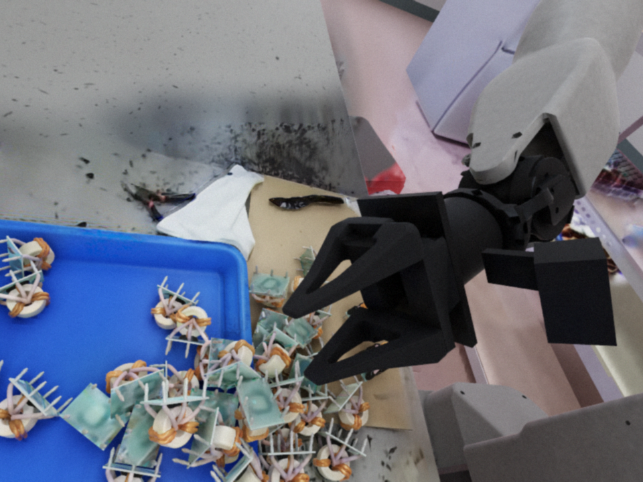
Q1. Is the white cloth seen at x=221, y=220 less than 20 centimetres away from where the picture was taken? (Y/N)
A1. N

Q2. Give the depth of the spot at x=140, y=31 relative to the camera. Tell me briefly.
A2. About 58.4 centimetres from the camera.

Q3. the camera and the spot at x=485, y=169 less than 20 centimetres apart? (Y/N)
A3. N

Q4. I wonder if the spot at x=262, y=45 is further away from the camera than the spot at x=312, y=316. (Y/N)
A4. Y

